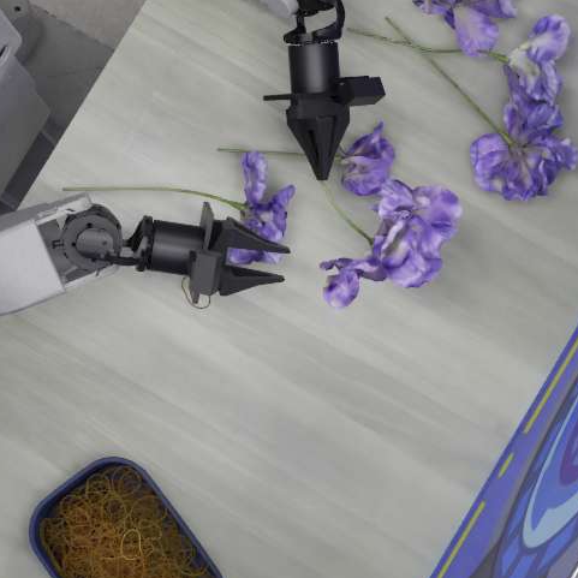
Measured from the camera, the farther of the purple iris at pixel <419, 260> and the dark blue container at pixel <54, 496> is the dark blue container.
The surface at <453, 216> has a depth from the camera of 1.6 meters.
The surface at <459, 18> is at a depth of 1.8 meters.
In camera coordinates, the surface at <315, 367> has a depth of 1.8 meters.
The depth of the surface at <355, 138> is 1.9 meters.
